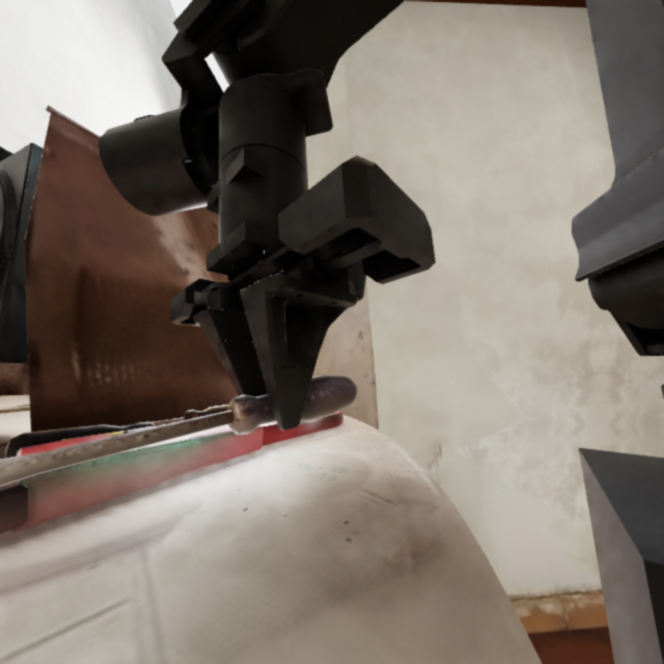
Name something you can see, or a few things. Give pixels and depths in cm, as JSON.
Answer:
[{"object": "dark blue screwdriver", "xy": [240, 418], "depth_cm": 12.2}]

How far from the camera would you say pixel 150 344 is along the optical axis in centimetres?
32.1

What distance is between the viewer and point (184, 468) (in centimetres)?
15.7

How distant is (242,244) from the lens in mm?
126

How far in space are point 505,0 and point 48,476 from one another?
6.755ft

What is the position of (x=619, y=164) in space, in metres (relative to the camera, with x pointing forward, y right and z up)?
(0.142, 0.164, 0.095)

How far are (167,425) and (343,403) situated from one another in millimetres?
102

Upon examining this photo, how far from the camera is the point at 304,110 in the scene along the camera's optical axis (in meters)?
0.167

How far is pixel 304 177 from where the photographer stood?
0.157m

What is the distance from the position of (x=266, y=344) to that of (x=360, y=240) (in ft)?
0.206

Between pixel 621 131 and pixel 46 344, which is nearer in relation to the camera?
pixel 621 131

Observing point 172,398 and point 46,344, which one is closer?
point 46,344

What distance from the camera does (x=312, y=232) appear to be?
0.084 m

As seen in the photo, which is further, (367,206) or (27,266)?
(27,266)

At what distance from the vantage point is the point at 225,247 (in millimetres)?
137

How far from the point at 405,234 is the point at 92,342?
0.340 metres

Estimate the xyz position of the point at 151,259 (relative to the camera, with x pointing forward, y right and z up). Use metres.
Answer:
(0.336, -0.243, 0.097)

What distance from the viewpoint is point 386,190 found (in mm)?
85
